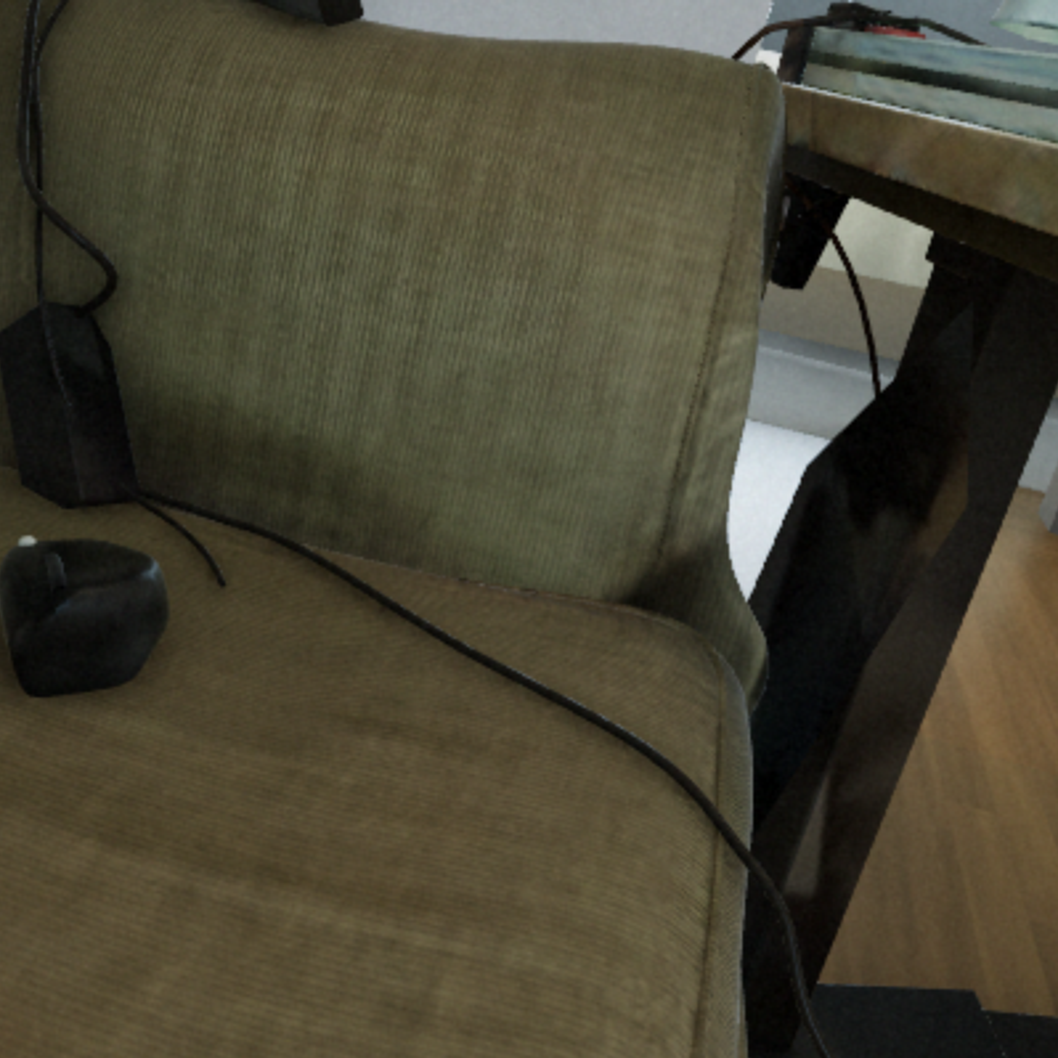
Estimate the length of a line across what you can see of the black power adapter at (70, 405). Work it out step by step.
Actual size ≈ 6.3 cm
Edges: (9, 418), (121, 396)
Size in pixels = √((121 - 9)² + (418 - 396)²) = 114 px
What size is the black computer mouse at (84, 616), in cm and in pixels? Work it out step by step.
Actual size ≈ 6.8 cm
Edges: (0, 616), (169, 616)
Size in pixels = 169 - 0 = 169 px
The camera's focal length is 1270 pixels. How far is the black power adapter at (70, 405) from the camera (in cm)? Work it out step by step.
Distance from the camera = focal length · actual size / size in pixels = 1270 · 6.3 / 114 = 70.2 cm
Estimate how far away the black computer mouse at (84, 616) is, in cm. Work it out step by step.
Distance from the camera = focal length · actual size / size in pixels = 1270 · 6.8 / 169 = 51.1 cm
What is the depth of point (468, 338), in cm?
64.4
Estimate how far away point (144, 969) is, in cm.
38.1
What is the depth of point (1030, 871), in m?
1.342
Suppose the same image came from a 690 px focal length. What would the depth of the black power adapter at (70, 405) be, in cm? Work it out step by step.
Distance from the camera = focal length · actual size / size in pixels = 690 · 6.3 / 114 = 38.1 cm
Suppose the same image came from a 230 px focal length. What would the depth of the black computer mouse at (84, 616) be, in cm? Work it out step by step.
Distance from the camera = focal length · actual size / size in pixels = 230 · 6.8 / 169 = 9.3 cm
